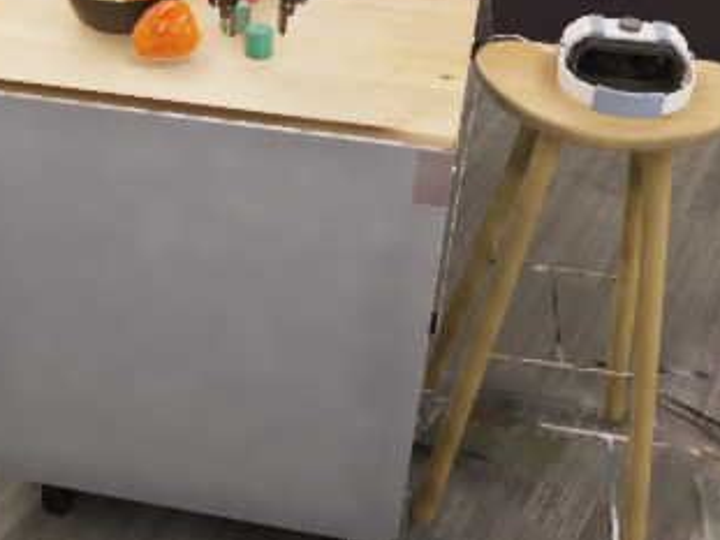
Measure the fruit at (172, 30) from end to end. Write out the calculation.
Physical size ≈ 8.3 cm
Endpoints: (134, 30), (198, 30)
Size in pixels = 198 − 134 = 64 px
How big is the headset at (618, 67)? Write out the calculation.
Physical size ≈ 20.8 cm
Endpoints: (555, 61), (693, 74)
Size in pixels = √((693 − 555)² + (74 − 61)²) = 139 px
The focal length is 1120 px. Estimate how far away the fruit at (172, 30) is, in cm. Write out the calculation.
Depth = focal length × physical size ÷ size in pixels = 1120 × 8.3 ÷ 64 = 145.2 cm
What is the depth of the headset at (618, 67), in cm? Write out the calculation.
Depth = focal length × physical size ÷ size in pixels = 1120 × 20.8 ÷ 139 = 167.6 cm
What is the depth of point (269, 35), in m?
1.479
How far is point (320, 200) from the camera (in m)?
1.426
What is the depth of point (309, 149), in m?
1.387
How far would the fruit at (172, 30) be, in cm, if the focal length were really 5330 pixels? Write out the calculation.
Depth = focal length × physical size ÷ size in pixels = 5330 × 8.3 ÷ 64 = 691.2 cm
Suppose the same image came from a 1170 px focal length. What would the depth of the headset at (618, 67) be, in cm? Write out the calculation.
Depth = focal length × physical size ÷ size in pixels = 1170 × 20.8 ÷ 139 = 175.1 cm
